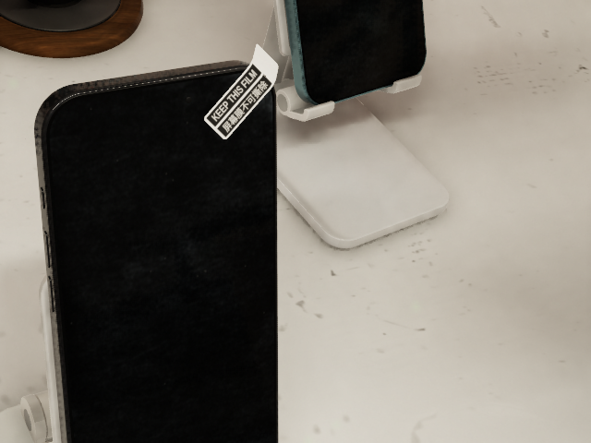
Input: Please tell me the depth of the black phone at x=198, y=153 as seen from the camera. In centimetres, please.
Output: 35.4 centimeters
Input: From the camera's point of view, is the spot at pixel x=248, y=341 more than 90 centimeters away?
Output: No
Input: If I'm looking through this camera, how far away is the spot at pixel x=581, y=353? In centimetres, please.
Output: 53.9 centimeters
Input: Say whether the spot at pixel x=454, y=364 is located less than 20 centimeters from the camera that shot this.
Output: No
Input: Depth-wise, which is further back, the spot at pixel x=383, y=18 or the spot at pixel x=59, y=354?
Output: The spot at pixel x=383, y=18
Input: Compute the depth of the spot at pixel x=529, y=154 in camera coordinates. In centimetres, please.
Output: 63.4 centimeters
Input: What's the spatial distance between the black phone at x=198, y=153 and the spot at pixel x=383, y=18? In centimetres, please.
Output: 22.9 centimeters
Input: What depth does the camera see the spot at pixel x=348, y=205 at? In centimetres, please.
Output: 56.8 centimeters
